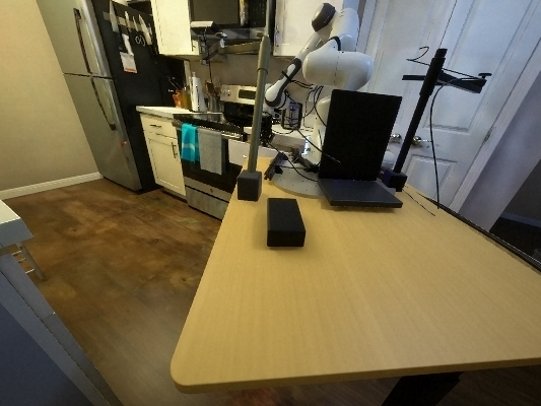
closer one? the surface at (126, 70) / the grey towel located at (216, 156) the grey towel located at (216, 156)
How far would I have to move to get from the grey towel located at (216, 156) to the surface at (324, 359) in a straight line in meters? 1.52 meters
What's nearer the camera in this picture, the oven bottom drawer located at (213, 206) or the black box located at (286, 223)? the black box
